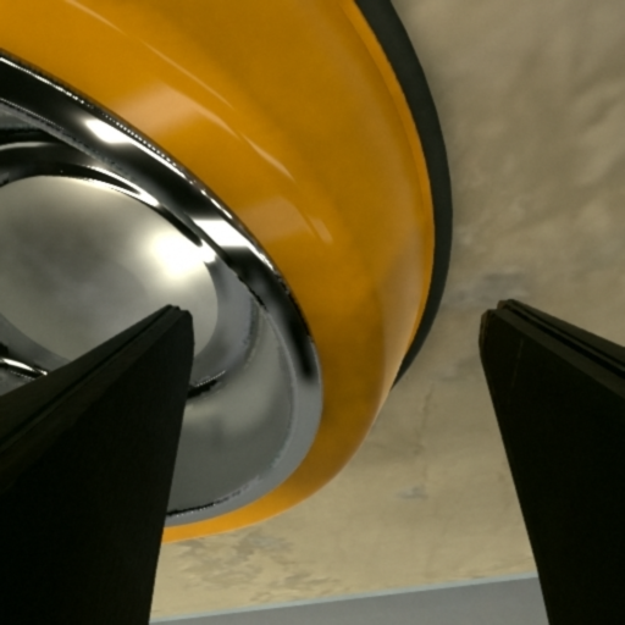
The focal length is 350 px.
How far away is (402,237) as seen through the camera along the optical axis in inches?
2.92

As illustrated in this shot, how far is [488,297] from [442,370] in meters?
0.036

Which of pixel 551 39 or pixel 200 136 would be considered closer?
pixel 200 136

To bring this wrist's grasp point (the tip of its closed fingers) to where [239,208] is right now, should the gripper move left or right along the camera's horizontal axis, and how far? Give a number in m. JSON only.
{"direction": "left", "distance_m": 0.017}

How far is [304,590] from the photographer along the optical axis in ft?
0.980

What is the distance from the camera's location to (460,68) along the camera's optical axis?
0.079 meters

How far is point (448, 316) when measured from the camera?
122 mm

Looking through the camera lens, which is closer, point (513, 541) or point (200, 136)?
point (200, 136)

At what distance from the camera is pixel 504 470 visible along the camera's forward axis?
183 millimetres

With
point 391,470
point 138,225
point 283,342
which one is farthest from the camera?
point 391,470

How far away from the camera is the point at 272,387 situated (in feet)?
0.328

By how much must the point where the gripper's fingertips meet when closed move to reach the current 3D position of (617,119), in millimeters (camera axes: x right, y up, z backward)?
(68, 59, -5)

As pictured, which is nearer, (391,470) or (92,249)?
(92,249)

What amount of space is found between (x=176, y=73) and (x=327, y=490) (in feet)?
0.658

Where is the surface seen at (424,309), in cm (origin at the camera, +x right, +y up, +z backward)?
(3.6, 0.1, -11.4)

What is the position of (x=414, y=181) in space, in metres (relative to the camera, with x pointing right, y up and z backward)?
(0.024, 0.031, -0.083)

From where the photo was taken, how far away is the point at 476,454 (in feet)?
0.570

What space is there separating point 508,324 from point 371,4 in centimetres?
6.8

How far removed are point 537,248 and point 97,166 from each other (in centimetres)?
12.4

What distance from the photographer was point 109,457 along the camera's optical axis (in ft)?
0.147

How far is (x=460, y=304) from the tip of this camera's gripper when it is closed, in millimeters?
60

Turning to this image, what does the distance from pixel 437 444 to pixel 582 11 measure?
0.521 feet

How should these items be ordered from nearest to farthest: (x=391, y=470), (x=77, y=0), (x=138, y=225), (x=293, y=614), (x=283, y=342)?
(x=77, y=0), (x=283, y=342), (x=138, y=225), (x=391, y=470), (x=293, y=614)

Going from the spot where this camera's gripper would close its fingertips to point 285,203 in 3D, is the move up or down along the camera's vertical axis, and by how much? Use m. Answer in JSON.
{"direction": "up", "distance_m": 0.028}

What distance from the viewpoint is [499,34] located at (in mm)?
75

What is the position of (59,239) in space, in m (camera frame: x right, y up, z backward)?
(-0.070, 0.020, -0.097)

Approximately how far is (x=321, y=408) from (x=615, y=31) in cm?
10.4
